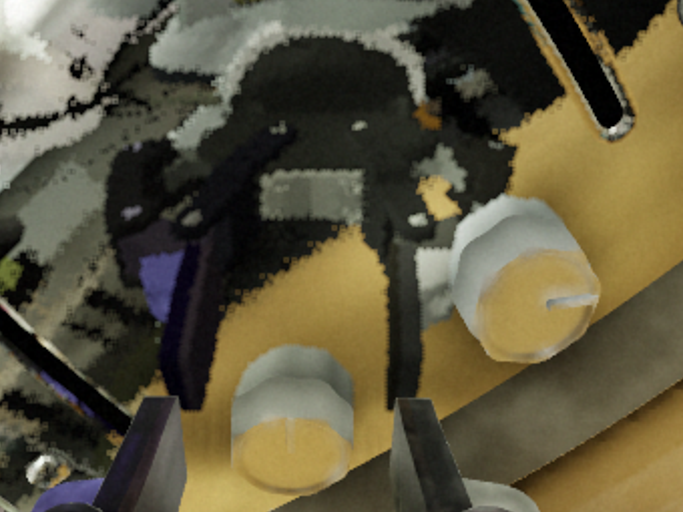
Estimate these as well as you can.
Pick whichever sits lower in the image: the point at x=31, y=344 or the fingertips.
the fingertips
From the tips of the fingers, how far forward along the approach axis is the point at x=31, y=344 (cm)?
1.2
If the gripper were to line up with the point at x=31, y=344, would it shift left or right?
left
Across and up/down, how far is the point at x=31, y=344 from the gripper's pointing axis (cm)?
6.1 to the left / 1.4 up
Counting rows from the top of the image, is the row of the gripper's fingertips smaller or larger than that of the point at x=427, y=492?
smaller
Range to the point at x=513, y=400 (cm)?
12.5
